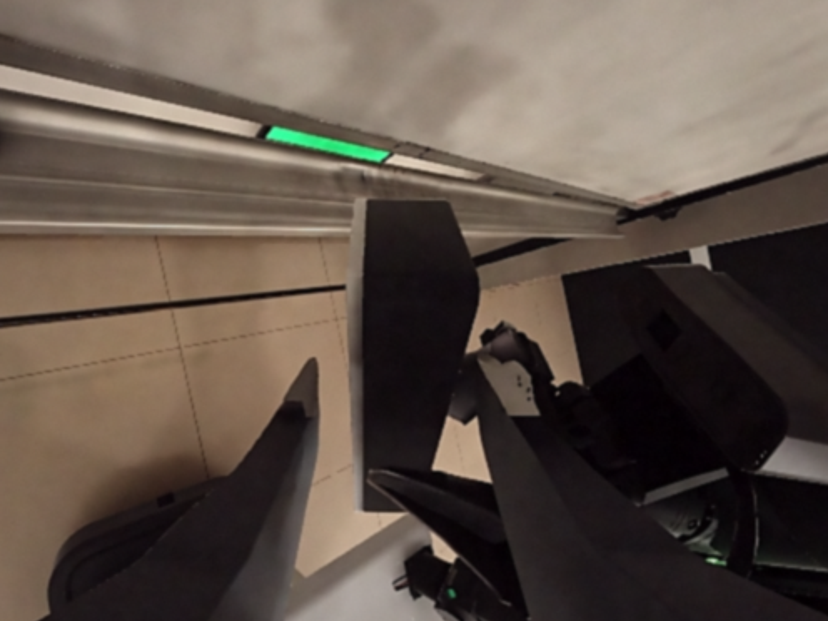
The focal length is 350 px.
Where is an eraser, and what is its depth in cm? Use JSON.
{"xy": [394, 384], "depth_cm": 9.1}
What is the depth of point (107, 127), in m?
0.204
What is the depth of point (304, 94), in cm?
22.4
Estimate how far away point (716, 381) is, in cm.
9.7
